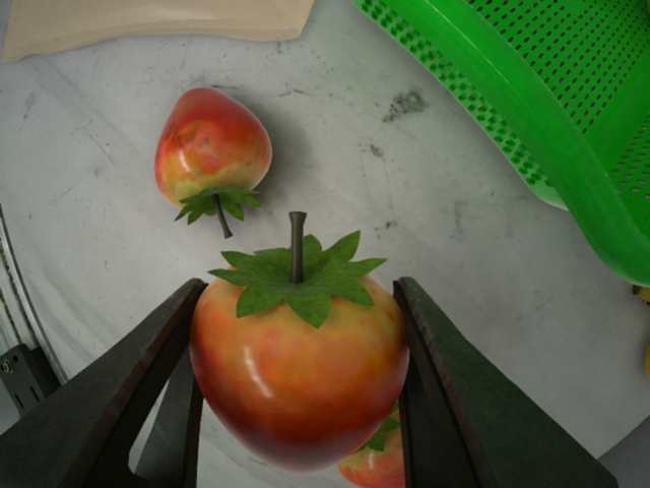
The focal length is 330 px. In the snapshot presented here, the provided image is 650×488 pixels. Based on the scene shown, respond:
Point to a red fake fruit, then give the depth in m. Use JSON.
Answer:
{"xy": [211, 145], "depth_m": 0.136}

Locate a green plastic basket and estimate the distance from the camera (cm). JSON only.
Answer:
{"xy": [585, 173], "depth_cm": 7.6}

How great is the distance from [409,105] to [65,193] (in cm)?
24.7

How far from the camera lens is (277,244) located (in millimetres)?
189

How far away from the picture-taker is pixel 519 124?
0.273 feet

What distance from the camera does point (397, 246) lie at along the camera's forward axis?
7.30 inches

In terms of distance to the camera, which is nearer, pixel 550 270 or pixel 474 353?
pixel 474 353

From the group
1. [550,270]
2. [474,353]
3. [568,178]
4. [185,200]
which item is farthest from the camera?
[550,270]

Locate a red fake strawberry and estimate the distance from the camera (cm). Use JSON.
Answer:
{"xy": [322, 325], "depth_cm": 6.4}

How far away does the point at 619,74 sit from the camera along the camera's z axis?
0.522 ft

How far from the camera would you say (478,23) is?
0.241 feet

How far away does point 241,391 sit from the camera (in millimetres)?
61

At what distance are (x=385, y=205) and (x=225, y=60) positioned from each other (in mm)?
133

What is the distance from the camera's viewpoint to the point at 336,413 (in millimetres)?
61

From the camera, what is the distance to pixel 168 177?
0.457 feet

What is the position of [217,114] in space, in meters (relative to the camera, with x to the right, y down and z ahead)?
(-0.050, -0.060, 0.142)

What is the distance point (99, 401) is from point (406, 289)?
7.4cm

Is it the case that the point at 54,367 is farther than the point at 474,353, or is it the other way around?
the point at 54,367

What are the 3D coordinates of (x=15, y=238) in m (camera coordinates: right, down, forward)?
(-0.268, -0.005, 0.200)

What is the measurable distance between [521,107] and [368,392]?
0.280 ft
